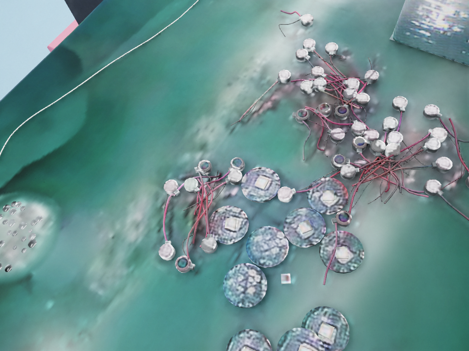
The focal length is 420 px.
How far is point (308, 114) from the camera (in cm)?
23.9
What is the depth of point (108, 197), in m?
0.235
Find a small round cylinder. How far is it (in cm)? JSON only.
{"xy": [190, 182], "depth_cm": 22.7}
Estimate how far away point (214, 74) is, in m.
0.269
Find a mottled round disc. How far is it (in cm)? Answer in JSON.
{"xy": [232, 228], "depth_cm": 21.3}
